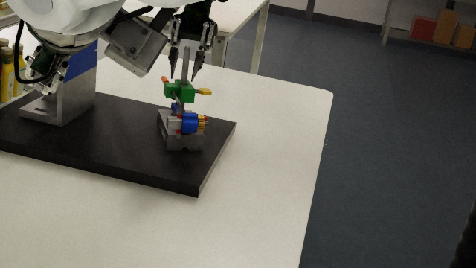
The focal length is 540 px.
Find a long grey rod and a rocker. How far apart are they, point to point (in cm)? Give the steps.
Long grey rod: pixel (187, 57), depth ≈ 84.6 cm
Rocker: pixel (192, 121), depth ≈ 88.0 cm
Gap in the image plane ≈ 9.9 cm
Depth gap = 88.0 - 84.6 = 3.4 cm
Total distance = √(gap in the image plane² + depth gap²) = √(9.9² + 3.4²) = 10.5 cm
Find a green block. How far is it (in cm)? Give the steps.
Position in the image: (187, 96)
Opposite edges: (163, 90), (211, 90)
Span in the image = 211 - 163 = 48 px
Real span ≈ 7.6 cm
Depth = focal length · real span / span in the image = 540 · 7.6 / 48 = 85.5 cm
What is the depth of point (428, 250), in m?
2.134
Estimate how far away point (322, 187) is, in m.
2.480
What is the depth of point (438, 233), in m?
2.264
